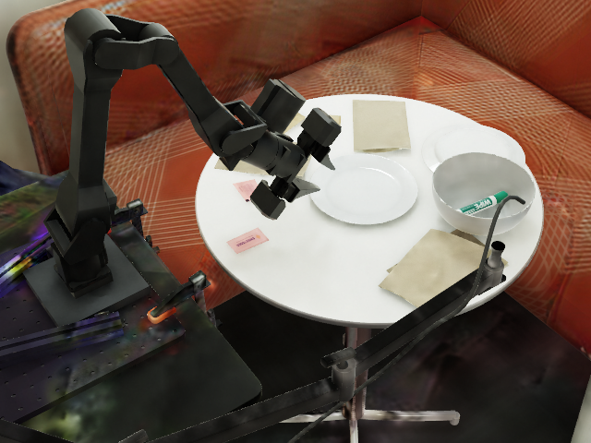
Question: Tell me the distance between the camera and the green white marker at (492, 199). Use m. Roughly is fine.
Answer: 1.4 metres.

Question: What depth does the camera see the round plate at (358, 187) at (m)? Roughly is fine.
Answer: 1.5 metres.

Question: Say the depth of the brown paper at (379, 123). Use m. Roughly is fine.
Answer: 1.6 metres.

